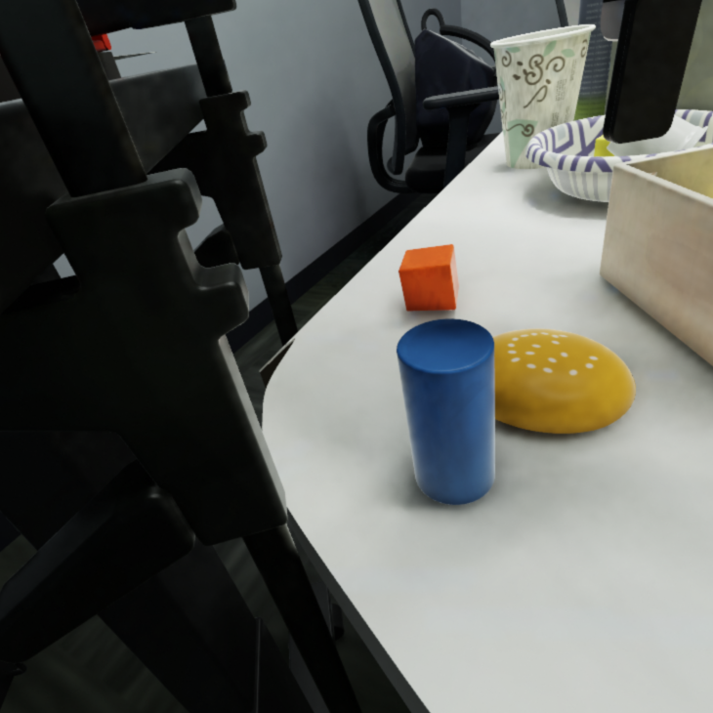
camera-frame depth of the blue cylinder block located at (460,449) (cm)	14.7
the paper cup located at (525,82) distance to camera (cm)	41.6
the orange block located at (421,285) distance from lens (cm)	26.5
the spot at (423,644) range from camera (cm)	12.9
